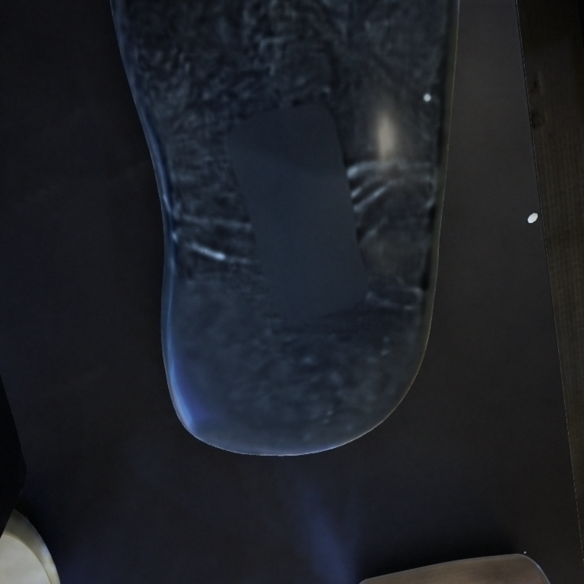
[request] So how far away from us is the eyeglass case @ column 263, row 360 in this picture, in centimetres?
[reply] 16.7 cm
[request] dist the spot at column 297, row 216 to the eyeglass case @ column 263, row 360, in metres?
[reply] 0.041 m
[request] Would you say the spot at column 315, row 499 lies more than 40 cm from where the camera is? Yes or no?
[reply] no
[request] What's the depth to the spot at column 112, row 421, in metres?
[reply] 0.226 m
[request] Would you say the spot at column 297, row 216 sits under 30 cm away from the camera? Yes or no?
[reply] yes
